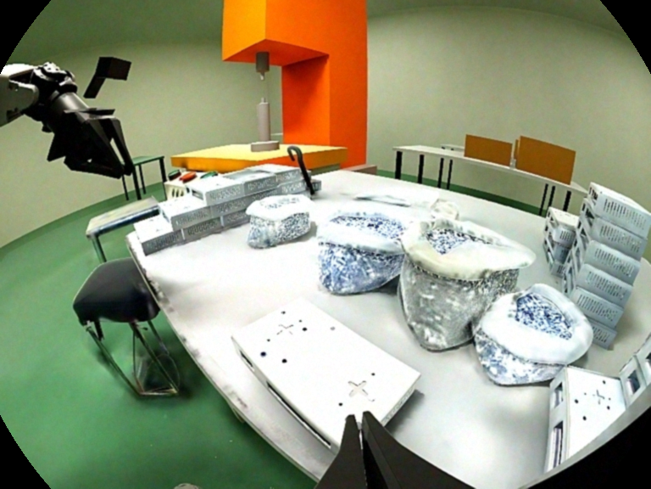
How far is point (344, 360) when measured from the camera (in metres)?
0.175

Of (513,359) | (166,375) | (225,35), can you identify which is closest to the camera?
(513,359)

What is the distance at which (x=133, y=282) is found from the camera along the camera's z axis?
0.648 metres

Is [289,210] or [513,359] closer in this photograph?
[513,359]

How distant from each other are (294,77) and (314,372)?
144.8cm

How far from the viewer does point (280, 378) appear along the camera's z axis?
16.0 cm

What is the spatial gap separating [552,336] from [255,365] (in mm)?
258

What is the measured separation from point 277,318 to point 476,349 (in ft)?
0.623

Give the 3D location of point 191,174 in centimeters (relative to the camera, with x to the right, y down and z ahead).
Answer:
(-51.1, -26.6, 84.5)

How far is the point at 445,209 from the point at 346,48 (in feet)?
3.669

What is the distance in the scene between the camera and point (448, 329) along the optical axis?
0.203m

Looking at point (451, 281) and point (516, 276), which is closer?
point (451, 281)

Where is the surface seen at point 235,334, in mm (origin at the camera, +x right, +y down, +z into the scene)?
(-77, 77, 196)

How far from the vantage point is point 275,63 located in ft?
3.698

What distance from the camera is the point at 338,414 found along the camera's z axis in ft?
0.442

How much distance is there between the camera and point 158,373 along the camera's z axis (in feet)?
2.928

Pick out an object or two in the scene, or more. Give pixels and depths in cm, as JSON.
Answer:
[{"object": "white metal casing", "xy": [323, 357], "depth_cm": 17.8}, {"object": "black stool", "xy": [116, 291], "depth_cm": 59.8}]

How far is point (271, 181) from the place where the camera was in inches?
20.01
